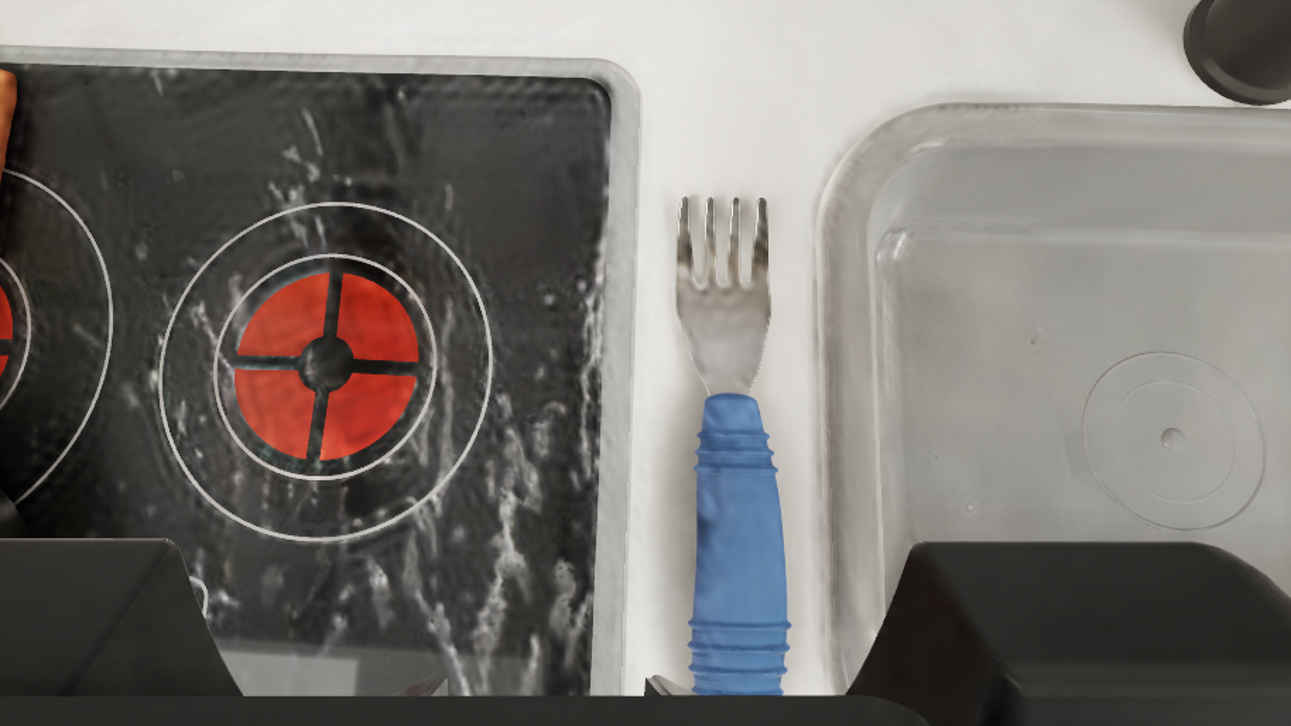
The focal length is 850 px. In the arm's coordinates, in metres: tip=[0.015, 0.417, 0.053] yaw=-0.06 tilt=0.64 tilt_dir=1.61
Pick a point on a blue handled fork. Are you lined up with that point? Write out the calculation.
Blue handled fork: pixel (735, 524)
Where the gripper would land if lowered vertically: (566, 628)
Offset right in the image ≈ 0.041 m
Offset up in the image ≈ 0.025 m
Image right, in the arm's axes = (cos(yaw), sin(yaw)) = (cos(-0.06), sin(-0.06)) = (0.998, -0.060)
Image up, in the arm's axes = (-sin(yaw), cos(yaw)) = (0.060, 0.998)
Move = offset right * image right + offset up * image up = 0.041 * (0.998, -0.060) + 0.025 * (0.060, 0.998) = (0.042, 0.022) m
New position = tip + move = (0.015, 0.417) + (0.042, 0.022) = (0.057, 0.439) m
Distance to move = sqrt(0.042^2 + 0.022^2) = 0.047 m
Lined up (within 0.02 m)? 0.047 >= 0.02, so no
